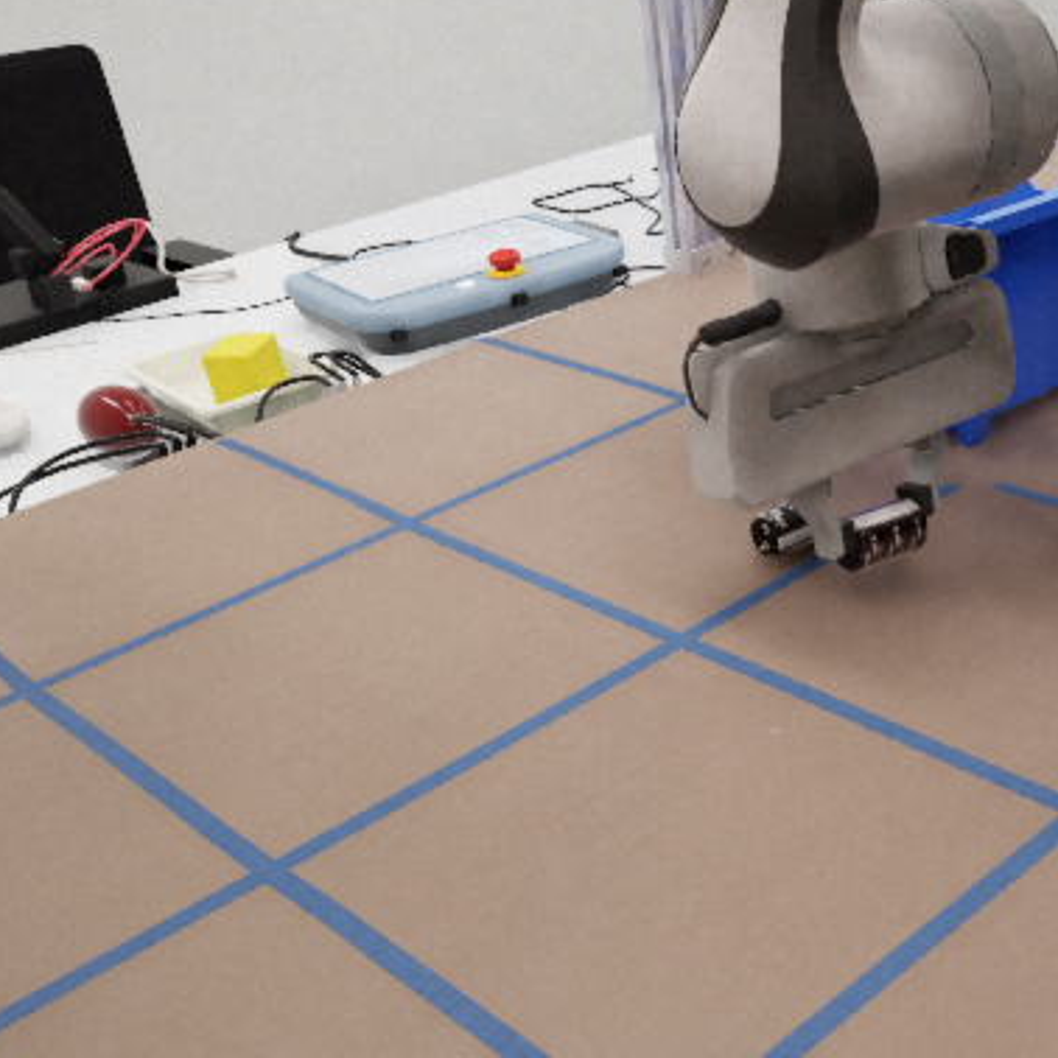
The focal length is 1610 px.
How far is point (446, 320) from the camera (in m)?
1.49
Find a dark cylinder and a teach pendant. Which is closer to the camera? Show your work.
Dark cylinder: at (883, 522), depth ≈ 84.0 cm
Teach pendant: at (415, 312), depth ≈ 146.4 cm
Depths: 84.0 < 146.4
Closer to the camera: dark cylinder
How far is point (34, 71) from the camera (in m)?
2.13
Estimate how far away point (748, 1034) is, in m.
0.57
